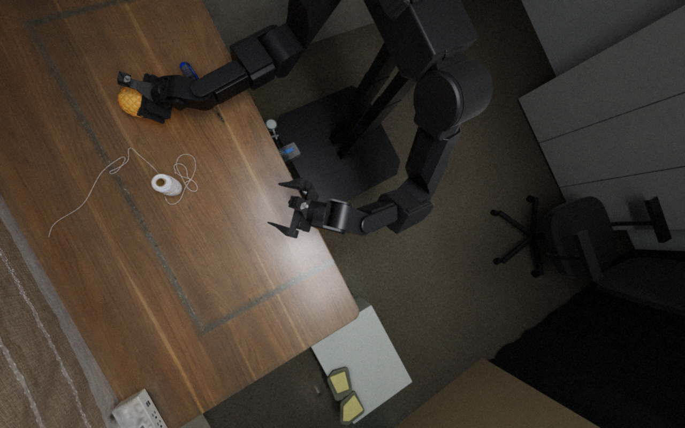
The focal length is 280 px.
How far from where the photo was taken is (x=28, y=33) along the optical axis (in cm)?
80.8

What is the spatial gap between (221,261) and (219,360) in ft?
0.999

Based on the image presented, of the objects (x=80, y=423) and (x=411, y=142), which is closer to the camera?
(x=80, y=423)

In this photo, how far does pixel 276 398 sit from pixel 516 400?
1.418 metres

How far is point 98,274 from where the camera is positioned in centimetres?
80.5

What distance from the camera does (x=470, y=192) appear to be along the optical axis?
2130 mm

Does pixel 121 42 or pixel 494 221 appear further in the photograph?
pixel 494 221

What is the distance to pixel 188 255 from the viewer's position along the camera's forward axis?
0.862 metres

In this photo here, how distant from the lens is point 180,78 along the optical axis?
0.721 metres

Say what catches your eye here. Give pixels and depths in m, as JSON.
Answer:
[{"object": "pale grey square platform", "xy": [367, 381], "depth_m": 1.587}, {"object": "white string spool", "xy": [166, 183], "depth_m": 0.771}]

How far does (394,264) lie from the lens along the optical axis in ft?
6.380

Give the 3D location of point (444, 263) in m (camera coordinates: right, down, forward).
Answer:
(0.749, 0.362, 2.036)

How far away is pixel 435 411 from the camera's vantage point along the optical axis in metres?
1.820

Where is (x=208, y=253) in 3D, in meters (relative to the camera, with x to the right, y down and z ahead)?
(-0.421, 0.125, 0.876)

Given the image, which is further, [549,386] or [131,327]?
[549,386]

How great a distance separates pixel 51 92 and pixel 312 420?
200.1cm

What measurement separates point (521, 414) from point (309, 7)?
2111 millimetres

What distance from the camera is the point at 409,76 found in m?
0.605
